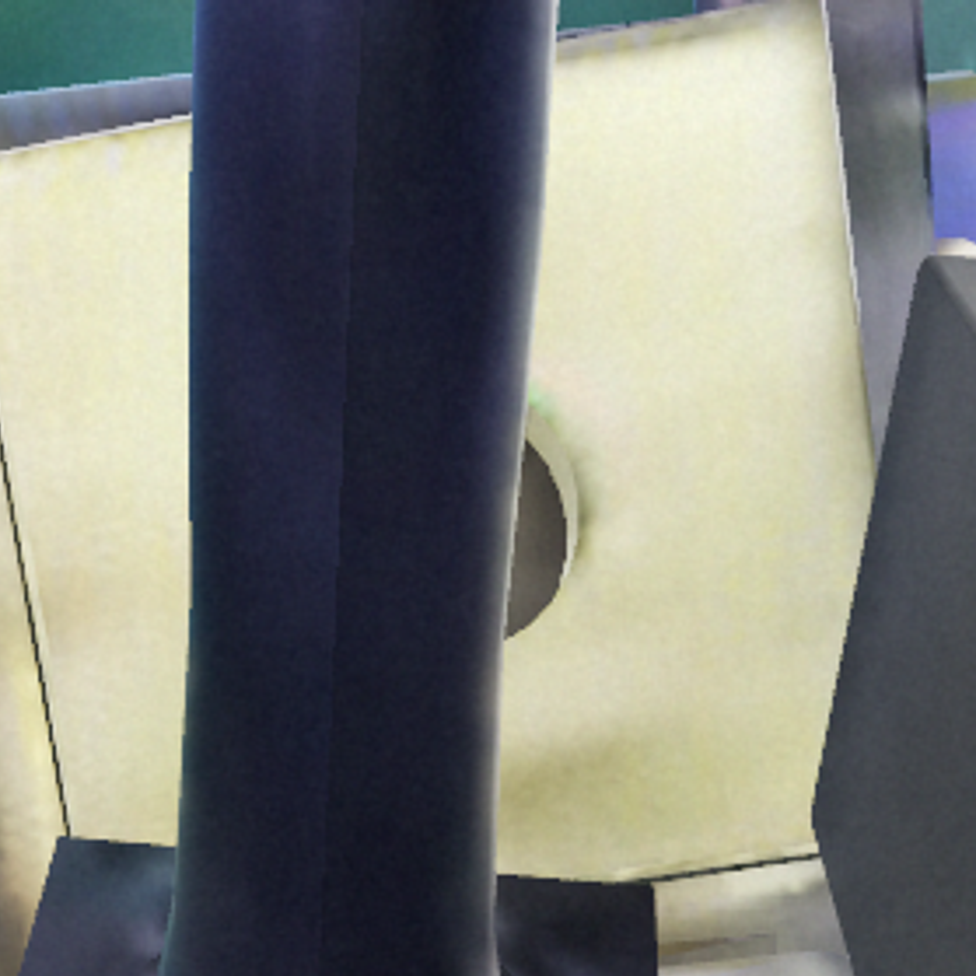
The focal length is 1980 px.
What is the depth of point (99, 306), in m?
0.161
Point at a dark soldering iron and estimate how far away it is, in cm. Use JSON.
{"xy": [355, 676], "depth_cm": 8.6}
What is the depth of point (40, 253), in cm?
16.2
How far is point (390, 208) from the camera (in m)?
0.072
